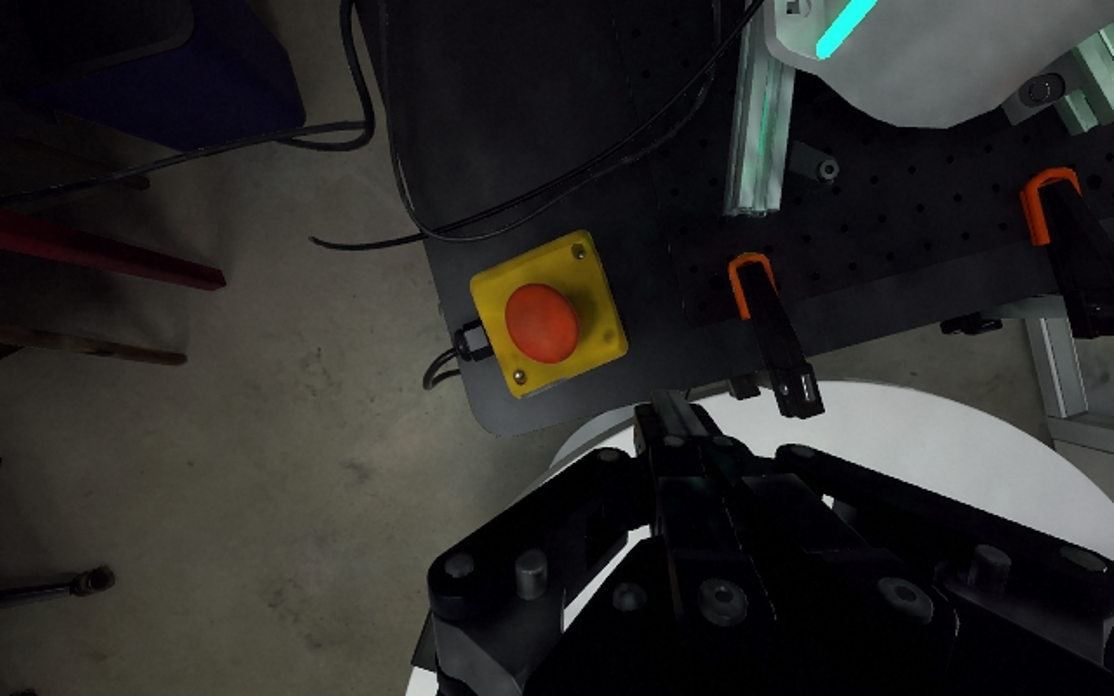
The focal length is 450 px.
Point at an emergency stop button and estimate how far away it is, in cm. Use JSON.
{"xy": [543, 341], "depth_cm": 20.4}
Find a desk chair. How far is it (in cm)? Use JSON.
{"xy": [94, 578], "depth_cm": 113.0}
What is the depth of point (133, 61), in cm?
71.5
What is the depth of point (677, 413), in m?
0.140
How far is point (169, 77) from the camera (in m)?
0.783
